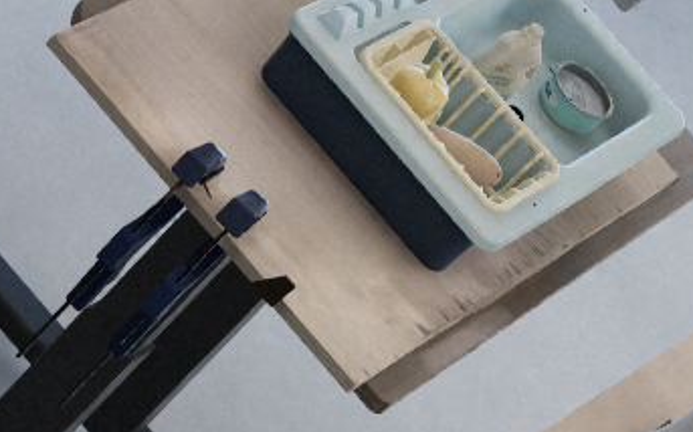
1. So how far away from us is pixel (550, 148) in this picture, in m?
roughly 4.13 m
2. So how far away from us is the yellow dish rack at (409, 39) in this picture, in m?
roughly 4.00 m
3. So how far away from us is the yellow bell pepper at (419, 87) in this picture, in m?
roughly 3.91 m
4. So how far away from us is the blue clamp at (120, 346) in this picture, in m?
roughly 3.88 m
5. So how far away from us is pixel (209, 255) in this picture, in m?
roughly 3.84 m
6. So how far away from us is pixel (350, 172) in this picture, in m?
roughly 3.94 m
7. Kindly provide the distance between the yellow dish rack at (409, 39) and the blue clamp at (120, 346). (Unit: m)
roughly 0.38 m
